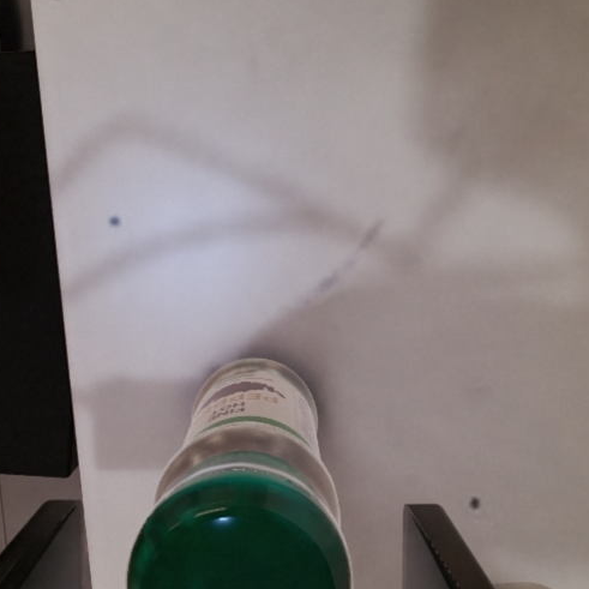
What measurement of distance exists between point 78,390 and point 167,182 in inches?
2.81

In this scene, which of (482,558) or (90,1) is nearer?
(90,1)

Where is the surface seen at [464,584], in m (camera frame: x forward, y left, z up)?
(0.099, -0.025, -0.042)

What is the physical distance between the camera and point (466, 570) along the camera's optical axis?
0.337 ft

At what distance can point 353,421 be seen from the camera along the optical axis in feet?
0.694

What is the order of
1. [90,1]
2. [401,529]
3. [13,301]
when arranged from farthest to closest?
[13,301] > [401,529] > [90,1]

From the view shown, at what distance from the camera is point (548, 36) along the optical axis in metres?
0.201

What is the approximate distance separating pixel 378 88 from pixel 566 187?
0.066 m

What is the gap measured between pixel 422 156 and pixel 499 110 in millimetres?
27

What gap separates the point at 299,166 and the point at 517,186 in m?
0.068

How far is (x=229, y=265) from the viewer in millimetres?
205

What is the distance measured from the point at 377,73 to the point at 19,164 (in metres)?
0.505

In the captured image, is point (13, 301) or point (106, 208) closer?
point (106, 208)

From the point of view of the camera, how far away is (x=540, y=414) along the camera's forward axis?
8.40 inches

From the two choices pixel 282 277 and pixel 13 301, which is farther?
pixel 13 301

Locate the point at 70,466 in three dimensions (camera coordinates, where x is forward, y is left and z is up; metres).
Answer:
(0.647, 0.222, -0.169)

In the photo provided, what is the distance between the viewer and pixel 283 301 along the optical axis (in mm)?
207

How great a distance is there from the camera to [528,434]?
0.214 meters

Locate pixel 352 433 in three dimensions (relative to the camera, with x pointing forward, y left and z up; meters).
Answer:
(0.212, -0.018, -0.044)

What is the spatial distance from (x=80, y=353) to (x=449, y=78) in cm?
14.3

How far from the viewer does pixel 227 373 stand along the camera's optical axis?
19.6 cm

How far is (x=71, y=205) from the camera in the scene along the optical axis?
20.1 centimetres

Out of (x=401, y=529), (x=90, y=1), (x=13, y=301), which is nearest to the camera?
(x=90, y=1)
